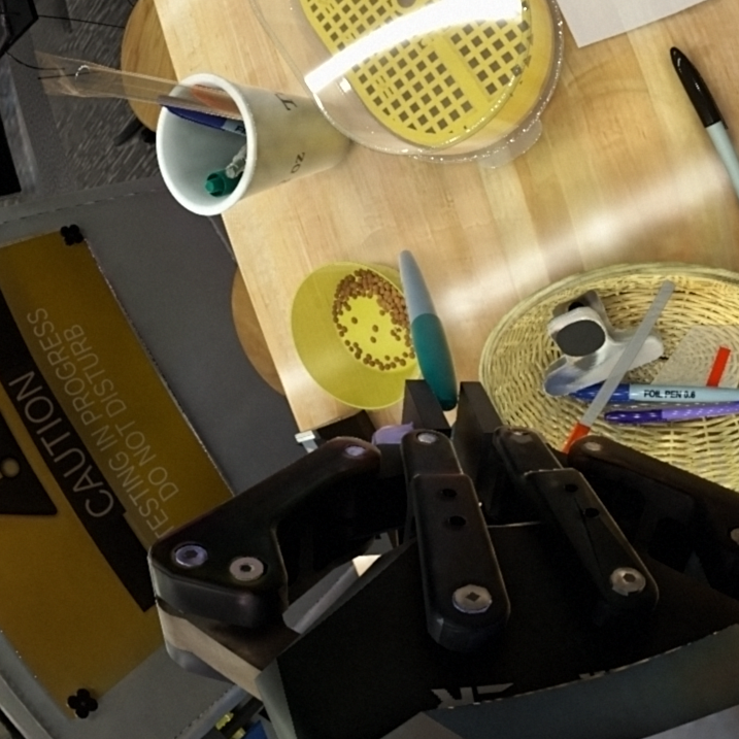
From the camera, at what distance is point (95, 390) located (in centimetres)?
102.5

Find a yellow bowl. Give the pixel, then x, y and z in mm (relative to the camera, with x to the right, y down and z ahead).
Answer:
[373, 392], at (3, 19, 444)

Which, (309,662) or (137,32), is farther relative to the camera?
(137,32)

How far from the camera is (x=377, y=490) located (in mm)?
118

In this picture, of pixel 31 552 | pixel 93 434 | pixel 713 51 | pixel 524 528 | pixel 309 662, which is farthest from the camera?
pixel 93 434

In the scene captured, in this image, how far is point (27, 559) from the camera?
80.2 cm

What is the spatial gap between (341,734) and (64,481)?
1.05 metres

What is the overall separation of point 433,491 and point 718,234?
1.000ft

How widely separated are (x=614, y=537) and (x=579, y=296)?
0.28m

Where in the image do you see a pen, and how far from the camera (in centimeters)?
(411,290), 22.0 centimeters

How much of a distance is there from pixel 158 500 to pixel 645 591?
111.3 cm

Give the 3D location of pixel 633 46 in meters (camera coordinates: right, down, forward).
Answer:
(0.171, -0.197, 0.267)

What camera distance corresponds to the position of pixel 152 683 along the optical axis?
87.6cm

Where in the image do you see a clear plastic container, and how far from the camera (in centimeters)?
(363,25), 28.4 centimeters

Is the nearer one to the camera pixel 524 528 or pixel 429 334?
pixel 524 528

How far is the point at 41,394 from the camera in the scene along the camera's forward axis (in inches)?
36.71

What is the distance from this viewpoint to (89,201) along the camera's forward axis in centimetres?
114.9

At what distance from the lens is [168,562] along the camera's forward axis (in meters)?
0.08

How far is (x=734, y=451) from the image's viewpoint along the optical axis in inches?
11.97

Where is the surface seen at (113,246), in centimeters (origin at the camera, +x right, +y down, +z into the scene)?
(-62.0, -28.7, 117.3)
